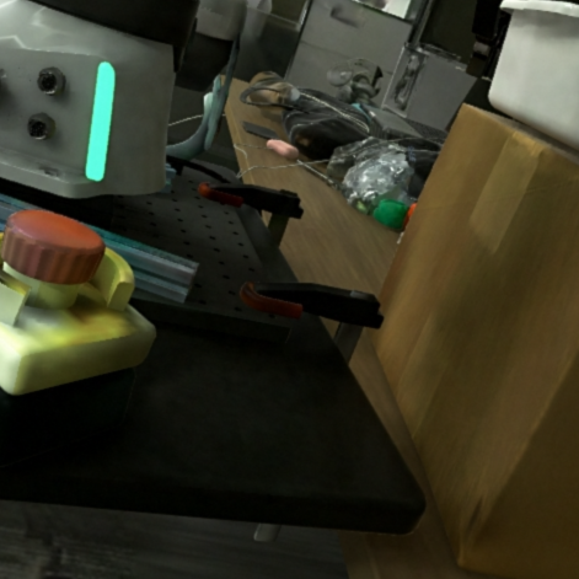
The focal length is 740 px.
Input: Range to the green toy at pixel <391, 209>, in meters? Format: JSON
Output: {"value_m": 1.226}
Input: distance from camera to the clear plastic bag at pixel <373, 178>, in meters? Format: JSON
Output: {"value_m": 1.298}
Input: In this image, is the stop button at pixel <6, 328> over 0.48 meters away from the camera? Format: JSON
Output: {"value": false}
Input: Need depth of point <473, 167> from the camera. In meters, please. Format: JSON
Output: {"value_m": 0.654}
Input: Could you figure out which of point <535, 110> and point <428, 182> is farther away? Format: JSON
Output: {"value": "point <428, 182>"}
